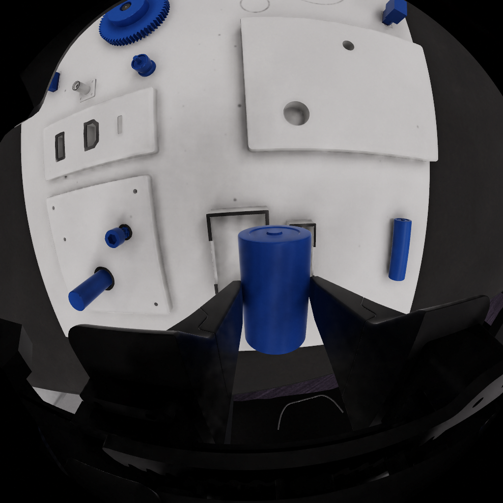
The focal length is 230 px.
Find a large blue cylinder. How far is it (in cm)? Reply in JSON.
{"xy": [264, 293], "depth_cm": 9.7}
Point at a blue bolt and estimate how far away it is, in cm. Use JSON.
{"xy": [112, 237], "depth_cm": 14.3}
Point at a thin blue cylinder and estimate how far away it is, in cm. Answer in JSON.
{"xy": [396, 270], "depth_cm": 16.2}
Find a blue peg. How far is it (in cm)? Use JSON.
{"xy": [81, 302], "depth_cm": 13.0}
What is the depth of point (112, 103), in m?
0.126
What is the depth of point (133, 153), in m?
0.139
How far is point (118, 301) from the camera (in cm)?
17.5
